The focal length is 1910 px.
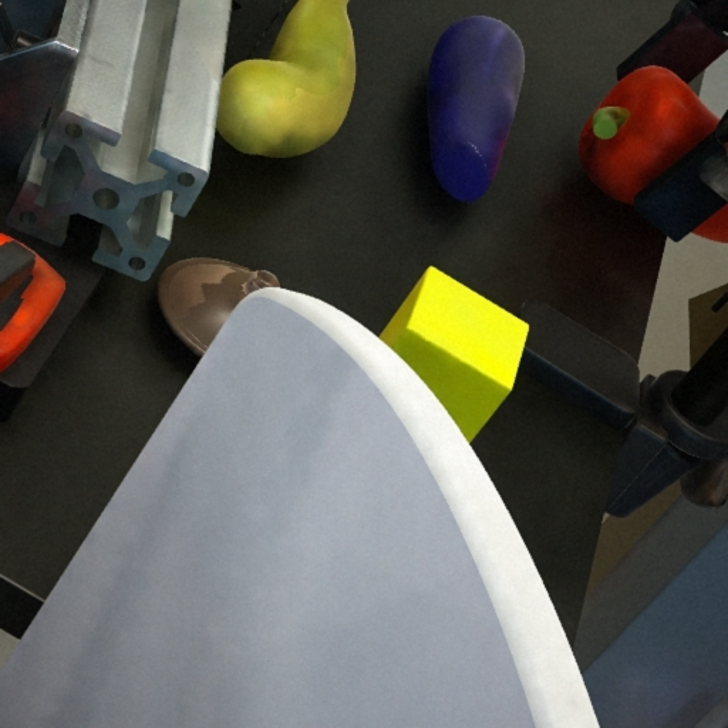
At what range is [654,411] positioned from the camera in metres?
0.586

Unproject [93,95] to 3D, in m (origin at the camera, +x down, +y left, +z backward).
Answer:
(-0.067, 0.067, -0.475)

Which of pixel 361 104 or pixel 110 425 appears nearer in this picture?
pixel 110 425

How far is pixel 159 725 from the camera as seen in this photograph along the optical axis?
335 mm

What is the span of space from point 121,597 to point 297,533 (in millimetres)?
70

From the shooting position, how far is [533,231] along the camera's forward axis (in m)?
0.642

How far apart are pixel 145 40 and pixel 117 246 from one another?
66 millimetres

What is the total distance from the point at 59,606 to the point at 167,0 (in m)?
0.220

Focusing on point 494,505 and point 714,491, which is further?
point 714,491

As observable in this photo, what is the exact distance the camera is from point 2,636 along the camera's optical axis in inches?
52.85

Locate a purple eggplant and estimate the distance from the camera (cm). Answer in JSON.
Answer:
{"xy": [484, 57], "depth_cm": 65.1}

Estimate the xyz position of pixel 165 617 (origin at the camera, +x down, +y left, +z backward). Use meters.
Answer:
(0.046, 0.036, -0.343)

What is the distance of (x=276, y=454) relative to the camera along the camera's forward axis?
0.318 metres

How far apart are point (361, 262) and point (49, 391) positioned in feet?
0.448

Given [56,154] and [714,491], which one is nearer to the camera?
[56,154]

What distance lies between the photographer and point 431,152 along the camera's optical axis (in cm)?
62.5

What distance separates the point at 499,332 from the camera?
477 mm

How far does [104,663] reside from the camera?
0.363 m
